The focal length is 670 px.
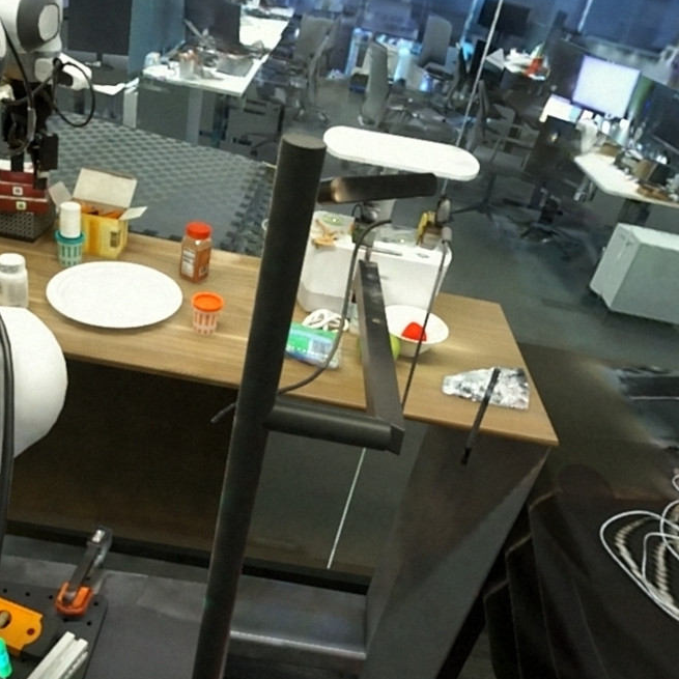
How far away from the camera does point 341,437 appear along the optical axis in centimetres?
49.4

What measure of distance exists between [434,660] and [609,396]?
648 mm

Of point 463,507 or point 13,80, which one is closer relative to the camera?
point 13,80

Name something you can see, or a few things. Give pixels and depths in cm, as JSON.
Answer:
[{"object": "white planter appliance", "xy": [361, 140], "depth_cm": 113.0}, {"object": "white plate", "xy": [124, 290], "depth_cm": 115.3}]

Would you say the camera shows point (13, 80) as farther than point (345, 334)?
No

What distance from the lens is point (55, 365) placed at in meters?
0.447

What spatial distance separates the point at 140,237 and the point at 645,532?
1.061 meters

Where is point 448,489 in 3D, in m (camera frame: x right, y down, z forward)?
(0.203, 0.283, 1.266)

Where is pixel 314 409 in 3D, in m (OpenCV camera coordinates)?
(-0.019, 0.052, 0.495)

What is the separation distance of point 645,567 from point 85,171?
1.187m

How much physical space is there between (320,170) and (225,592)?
383mm

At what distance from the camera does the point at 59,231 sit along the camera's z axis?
3.848 feet

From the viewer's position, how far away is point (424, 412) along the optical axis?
1.039 meters

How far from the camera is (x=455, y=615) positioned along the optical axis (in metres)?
1.295

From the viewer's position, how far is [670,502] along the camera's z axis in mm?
1146

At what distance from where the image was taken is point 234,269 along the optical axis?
131.7cm

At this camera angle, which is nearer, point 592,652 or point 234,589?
point 234,589

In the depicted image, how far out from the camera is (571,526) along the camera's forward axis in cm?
105.2
